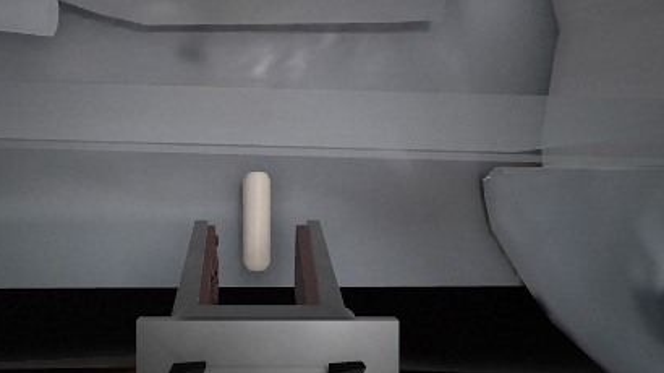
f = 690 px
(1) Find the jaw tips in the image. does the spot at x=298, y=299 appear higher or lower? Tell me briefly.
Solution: In the image, the spot at x=298, y=299 appears lower than the jaw tips.
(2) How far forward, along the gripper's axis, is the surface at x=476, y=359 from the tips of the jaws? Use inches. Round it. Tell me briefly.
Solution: About 3 in along the axis.
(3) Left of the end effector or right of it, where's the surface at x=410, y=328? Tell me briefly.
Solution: Right!
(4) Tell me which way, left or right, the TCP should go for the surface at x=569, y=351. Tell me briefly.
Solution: Confirmed: right.
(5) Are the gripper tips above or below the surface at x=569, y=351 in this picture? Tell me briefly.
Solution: The gripper tips appear above the surface at x=569, y=351 in the picture.
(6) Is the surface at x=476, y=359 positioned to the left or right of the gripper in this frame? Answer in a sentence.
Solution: It's right for the surface at x=476, y=359.
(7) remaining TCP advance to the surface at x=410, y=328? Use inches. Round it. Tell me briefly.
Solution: 3 in.
